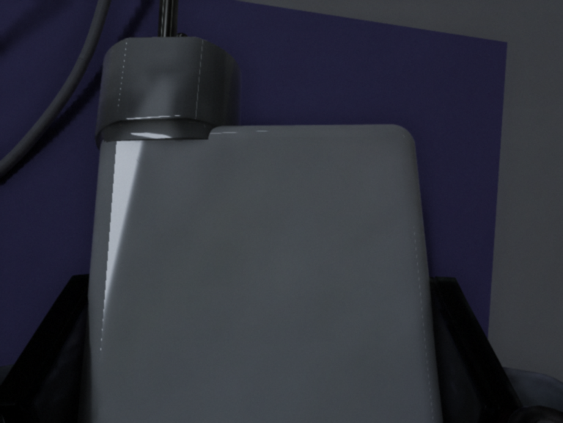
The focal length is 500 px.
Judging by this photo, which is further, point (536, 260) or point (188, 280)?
point (536, 260)

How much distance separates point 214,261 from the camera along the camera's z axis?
0.345ft

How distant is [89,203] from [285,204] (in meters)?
0.073

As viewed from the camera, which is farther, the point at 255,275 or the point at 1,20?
the point at 1,20

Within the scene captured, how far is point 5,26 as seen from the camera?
6.60 inches

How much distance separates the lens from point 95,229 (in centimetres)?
10.8

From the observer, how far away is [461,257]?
0.148 metres

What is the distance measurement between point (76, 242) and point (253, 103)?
0.225 ft

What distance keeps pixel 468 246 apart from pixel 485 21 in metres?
0.079

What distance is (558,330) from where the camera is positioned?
14.3 centimetres

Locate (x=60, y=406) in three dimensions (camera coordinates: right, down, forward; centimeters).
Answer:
(-4.0, 3.5, 9.1)

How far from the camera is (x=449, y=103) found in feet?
0.527

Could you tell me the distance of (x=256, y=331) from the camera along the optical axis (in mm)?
101

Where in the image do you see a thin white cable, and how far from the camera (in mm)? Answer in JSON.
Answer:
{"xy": [51, 114], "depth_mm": 153}

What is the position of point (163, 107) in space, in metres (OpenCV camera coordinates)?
(-0.026, -0.023, 0.111)

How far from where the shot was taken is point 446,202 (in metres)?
0.152

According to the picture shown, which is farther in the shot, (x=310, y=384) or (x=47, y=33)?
(x=47, y=33)
